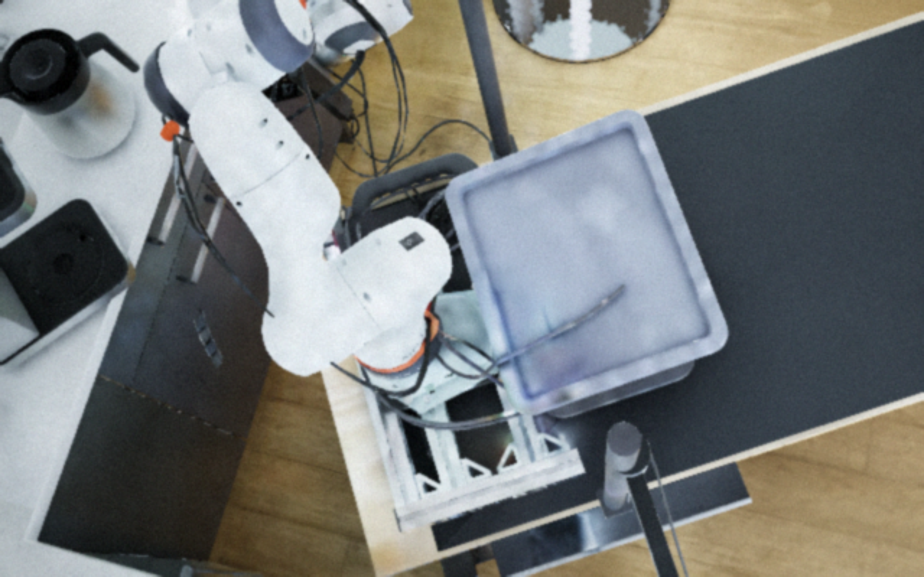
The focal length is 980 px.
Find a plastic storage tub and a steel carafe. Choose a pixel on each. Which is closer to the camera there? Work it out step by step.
Plastic storage tub: pixel (586, 212), depth ≈ 138.1 cm
Steel carafe: pixel (88, 113), depth ≈ 153.6 cm
Depths: 138.1 < 153.6
Answer: plastic storage tub
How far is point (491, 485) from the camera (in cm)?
147.2
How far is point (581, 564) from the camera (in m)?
2.23
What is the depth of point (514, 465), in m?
1.48
